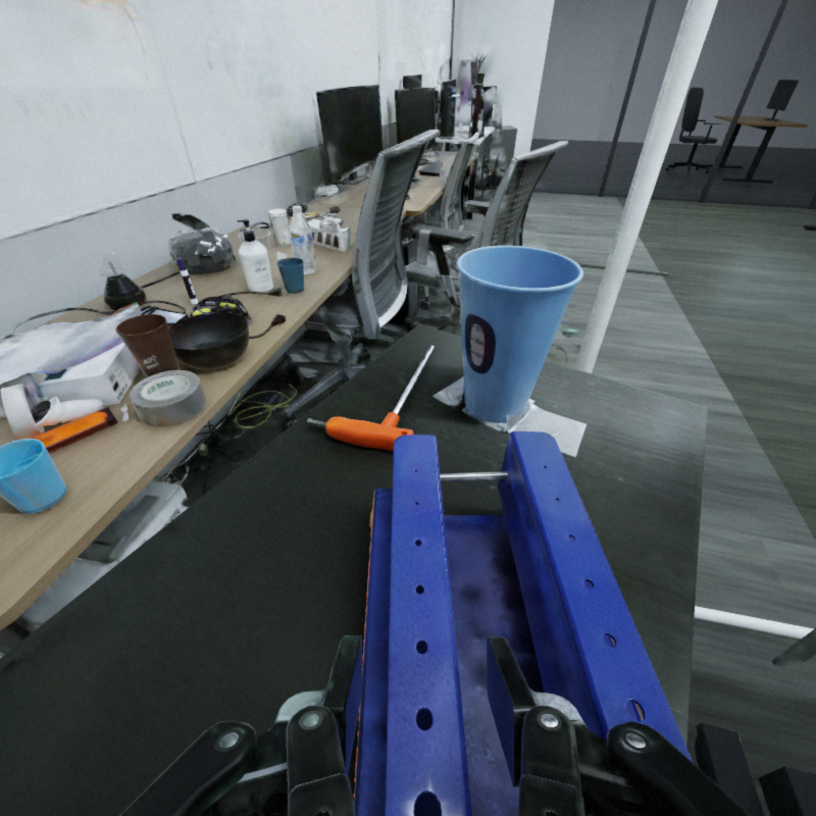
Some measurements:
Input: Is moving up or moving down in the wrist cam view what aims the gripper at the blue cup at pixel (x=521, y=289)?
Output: up
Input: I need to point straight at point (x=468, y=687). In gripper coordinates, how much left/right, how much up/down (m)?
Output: right: 0.025 and down: 0.051
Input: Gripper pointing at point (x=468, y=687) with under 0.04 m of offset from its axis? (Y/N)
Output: N
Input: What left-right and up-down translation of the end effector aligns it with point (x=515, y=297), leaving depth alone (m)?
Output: right: 0.066 and up: 0.165
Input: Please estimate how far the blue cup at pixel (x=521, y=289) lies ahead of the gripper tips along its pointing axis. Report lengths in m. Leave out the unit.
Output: 0.120
